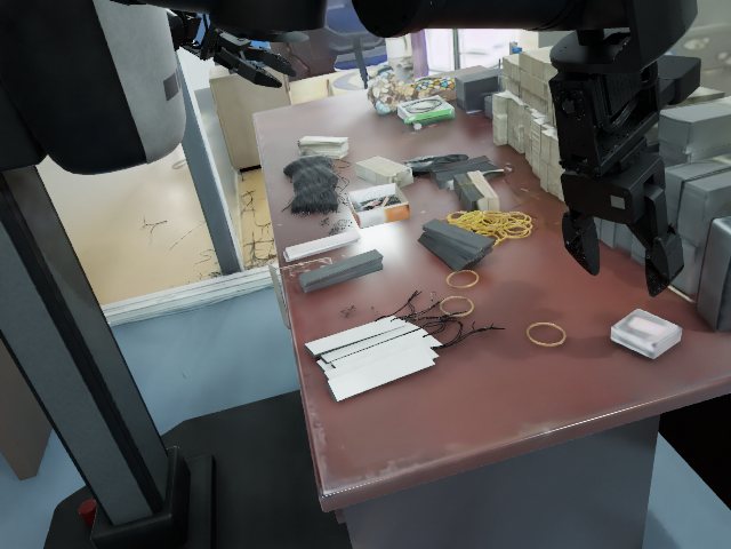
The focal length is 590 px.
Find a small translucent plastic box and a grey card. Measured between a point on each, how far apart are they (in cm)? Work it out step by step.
Small translucent plastic box: pixel (669, 344), depth ≈ 66.2 cm
Grey card: pixel (311, 276), depth ≈ 89.6 cm
Offset in the image plane ≈ 43.3 cm
Depth offset = 89.6 − 66.2 = 23.4 cm
Straight-line distance = √(offset in the image plane² + depth offset²) = √(43.3² + 23.4²) = 49.2 cm
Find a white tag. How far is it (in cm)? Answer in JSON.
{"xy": [414, 334], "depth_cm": 75.4}
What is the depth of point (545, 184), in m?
1.07
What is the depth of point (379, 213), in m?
1.04
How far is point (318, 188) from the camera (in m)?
1.21
